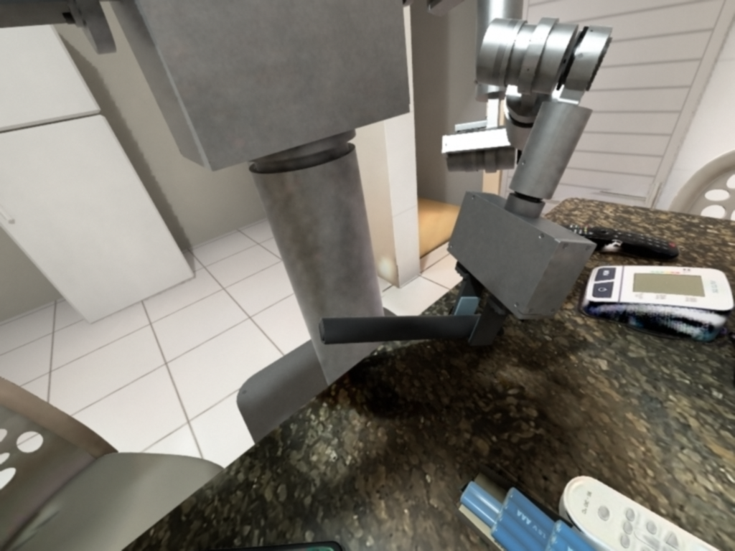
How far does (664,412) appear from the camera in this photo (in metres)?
0.308

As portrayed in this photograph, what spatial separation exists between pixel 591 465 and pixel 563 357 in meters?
0.125

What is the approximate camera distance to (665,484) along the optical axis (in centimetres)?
26.2

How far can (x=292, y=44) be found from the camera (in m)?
0.319

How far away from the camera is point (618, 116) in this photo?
1588 millimetres

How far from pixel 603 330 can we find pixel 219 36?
1.762 feet

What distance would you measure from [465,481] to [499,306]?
6.67 inches

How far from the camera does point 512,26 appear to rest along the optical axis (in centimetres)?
26.7

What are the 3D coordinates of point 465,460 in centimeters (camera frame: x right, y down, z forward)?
(9.4, 17.9, 30.0)

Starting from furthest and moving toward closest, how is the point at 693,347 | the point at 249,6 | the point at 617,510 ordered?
1. the point at 693,347
2. the point at 249,6
3. the point at 617,510

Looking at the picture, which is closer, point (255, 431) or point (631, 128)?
point (255, 431)

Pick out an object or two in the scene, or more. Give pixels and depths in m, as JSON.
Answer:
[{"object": "white blood pressure monitor", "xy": [669, 299], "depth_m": 0.368}, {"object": "black remote back cover", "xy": [428, 325], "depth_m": 0.370}]

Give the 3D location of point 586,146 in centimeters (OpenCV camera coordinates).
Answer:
(122.4, -72.1, 174.4)

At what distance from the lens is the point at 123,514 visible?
2.007 feet

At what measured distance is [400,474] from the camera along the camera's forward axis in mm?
299

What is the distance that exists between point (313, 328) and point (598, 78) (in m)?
1.948

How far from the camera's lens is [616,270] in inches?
17.42

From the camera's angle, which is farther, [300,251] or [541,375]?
[300,251]
